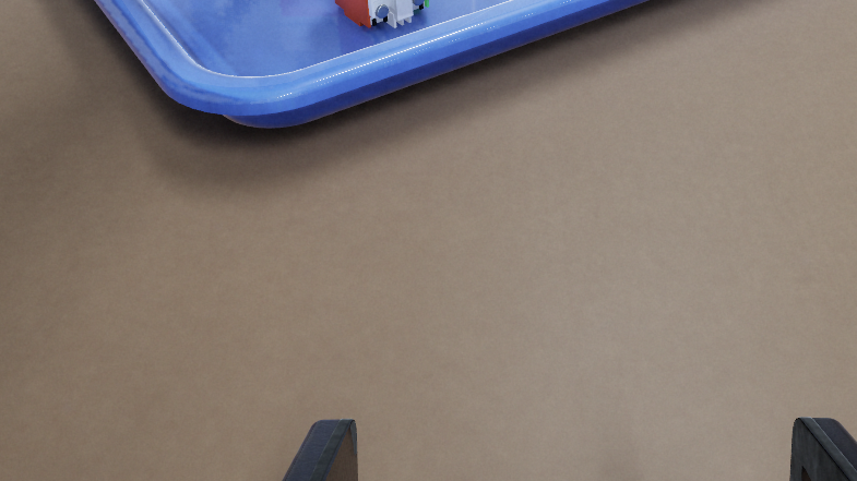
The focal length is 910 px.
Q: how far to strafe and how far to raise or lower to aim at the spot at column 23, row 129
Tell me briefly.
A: Correction is 17.6cm left and 4.2cm up.
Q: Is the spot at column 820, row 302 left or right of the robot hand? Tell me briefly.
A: Pretty sure it's right.
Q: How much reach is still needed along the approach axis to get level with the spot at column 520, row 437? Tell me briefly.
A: That'd be 6.4cm.
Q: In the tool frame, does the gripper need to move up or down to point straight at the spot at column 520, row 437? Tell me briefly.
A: The gripper should go down.
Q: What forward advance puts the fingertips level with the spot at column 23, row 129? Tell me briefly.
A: About 17.2cm, forward only.
